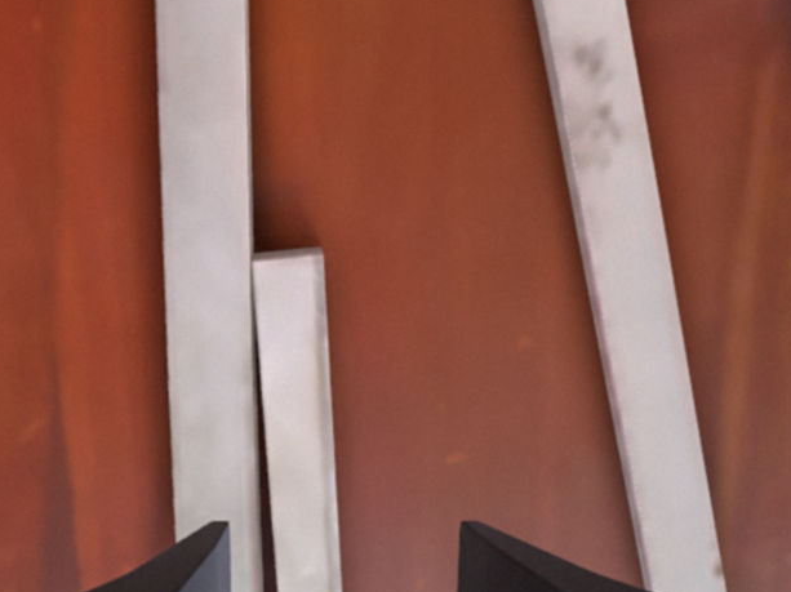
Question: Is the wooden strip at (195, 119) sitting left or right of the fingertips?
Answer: Left.

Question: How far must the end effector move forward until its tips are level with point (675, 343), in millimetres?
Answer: About 39 millimeters.

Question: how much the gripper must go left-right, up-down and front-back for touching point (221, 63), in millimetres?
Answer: 21 millimeters left / 77 millimeters up / 35 millimeters forward.

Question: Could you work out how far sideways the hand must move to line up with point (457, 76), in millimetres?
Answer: 24 millimeters right.

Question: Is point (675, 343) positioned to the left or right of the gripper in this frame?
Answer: Right.

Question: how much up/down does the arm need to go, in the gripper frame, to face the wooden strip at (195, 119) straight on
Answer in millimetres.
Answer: 67 millimeters up.

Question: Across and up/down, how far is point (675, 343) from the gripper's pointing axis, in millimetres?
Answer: 68 millimeters right / 22 millimeters up.

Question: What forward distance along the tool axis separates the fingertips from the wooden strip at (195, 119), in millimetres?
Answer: About 35 millimeters.

